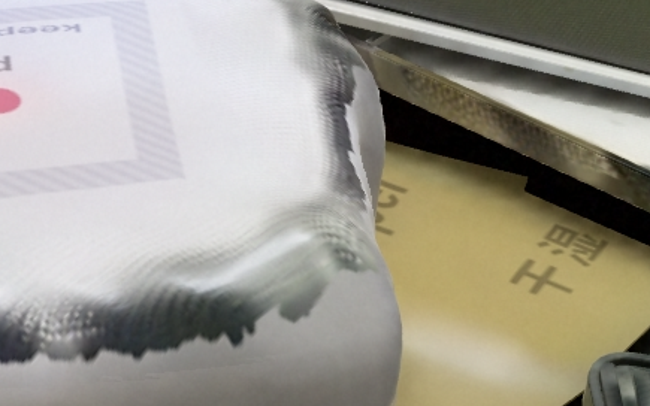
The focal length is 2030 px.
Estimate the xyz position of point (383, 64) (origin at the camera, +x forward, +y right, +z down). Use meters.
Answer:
(0.338, 0.010, -0.023)

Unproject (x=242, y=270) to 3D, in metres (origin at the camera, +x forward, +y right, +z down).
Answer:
(0.232, -0.009, 0.008)

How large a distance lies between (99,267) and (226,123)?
0.03 m

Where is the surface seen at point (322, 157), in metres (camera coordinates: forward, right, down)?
(0.253, 0.000, -0.006)

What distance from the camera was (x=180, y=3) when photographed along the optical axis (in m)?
0.28

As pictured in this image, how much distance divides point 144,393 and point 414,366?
80 millimetres

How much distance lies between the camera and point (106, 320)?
0.748 feet

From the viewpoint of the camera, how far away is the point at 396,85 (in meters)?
0.34

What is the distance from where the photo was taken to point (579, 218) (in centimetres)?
33.2

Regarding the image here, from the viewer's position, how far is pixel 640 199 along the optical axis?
31.9cm

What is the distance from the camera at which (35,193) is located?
0.24m

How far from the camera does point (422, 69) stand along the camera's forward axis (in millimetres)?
335

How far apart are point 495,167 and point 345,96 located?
3.47 inches

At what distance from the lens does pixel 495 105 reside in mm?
328

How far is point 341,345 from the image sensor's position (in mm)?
232
